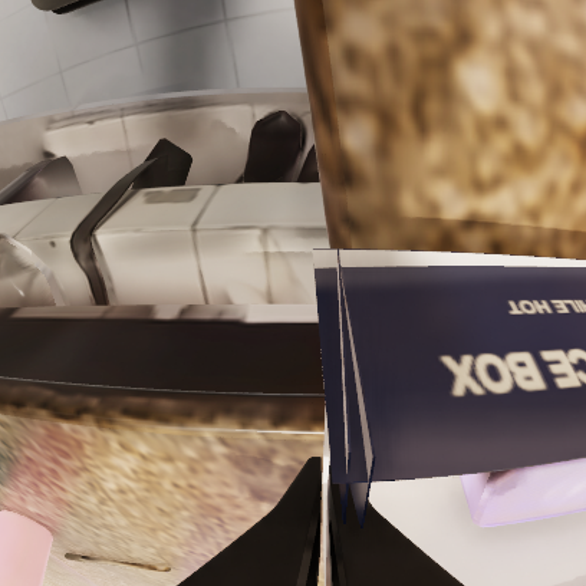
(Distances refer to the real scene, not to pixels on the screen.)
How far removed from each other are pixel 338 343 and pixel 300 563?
0.128ft

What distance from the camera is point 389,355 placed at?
0.075 m

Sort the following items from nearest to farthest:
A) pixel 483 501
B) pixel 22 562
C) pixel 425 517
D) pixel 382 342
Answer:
pixel 382 342
pixel 483 501
pixel 425 517
pixel 22 562

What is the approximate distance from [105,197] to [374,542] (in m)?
0.439

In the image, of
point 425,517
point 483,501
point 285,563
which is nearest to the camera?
point 285,563

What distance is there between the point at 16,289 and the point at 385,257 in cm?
38.9

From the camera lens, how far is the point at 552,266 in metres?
0.094

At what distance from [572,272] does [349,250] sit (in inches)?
2.22

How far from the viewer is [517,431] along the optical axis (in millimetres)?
60

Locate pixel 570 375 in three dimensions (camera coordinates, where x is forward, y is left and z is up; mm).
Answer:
(67, -51, -15)

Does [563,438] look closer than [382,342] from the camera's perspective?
Yes

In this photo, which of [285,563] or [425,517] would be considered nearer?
[285,563]

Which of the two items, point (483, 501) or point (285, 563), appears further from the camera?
point (483, 501)

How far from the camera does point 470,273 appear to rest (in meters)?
0.093

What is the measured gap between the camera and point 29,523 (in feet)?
0.988

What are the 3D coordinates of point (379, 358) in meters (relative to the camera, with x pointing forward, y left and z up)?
(0.075, -0.015, -0.012)

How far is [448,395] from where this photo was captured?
6.7 cm

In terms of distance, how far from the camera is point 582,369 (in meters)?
0.068

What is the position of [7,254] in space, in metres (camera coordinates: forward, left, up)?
(0.355, 0.274, 0.041)

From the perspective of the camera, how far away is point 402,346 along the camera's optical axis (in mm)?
77

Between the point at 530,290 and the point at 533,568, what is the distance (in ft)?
0.375

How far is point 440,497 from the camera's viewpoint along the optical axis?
0.152 metres
